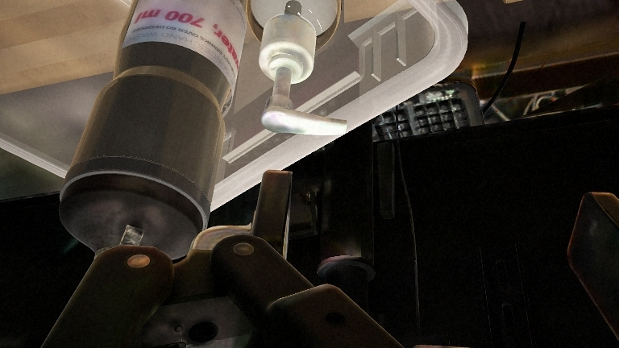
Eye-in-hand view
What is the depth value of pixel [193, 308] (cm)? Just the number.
11.0
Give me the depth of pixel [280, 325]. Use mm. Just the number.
92
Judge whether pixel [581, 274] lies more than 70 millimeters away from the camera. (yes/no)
Yes
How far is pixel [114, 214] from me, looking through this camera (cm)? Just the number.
27.1
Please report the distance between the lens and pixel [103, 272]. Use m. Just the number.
0.103
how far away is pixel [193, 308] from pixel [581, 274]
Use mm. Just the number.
100
